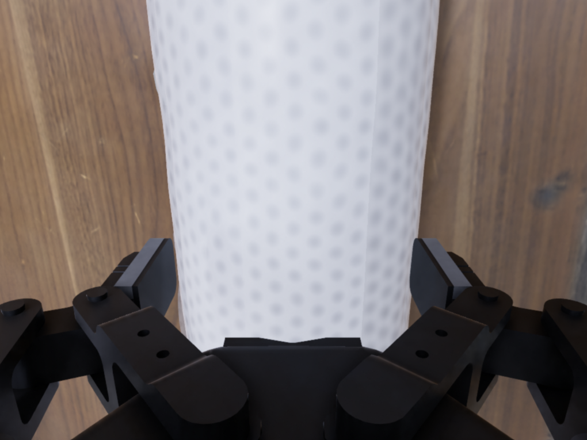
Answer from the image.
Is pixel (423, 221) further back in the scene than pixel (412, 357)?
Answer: yep
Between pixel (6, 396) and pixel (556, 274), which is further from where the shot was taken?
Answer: pixel (556, 274)
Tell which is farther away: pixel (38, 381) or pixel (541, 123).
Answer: pixel (541, 123)
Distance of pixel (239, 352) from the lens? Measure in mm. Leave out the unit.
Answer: 97
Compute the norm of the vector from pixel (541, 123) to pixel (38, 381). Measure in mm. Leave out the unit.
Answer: 272
